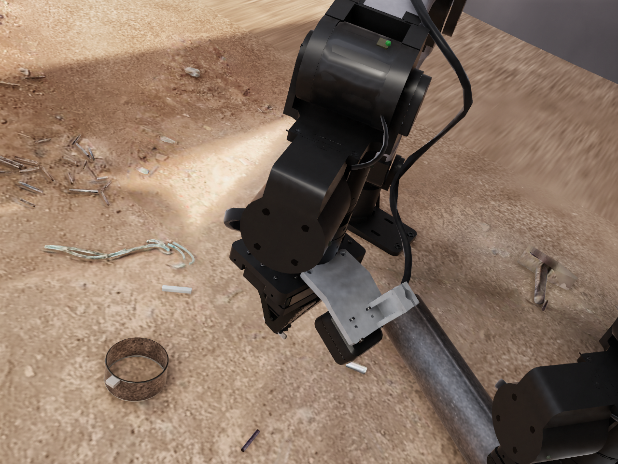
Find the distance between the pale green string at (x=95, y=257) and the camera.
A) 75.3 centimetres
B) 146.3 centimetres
A

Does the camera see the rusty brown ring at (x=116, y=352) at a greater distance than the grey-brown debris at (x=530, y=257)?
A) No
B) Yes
A

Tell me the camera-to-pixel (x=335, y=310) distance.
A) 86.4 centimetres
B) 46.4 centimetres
B

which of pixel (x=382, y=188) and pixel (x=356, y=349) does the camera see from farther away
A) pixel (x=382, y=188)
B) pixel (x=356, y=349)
A

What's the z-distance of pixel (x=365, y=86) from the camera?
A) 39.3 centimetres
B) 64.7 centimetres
A

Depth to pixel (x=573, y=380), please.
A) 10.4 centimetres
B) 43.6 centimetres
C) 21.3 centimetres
B

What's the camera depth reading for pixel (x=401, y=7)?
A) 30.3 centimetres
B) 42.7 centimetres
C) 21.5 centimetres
B

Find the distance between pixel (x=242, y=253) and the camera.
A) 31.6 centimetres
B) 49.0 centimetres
B

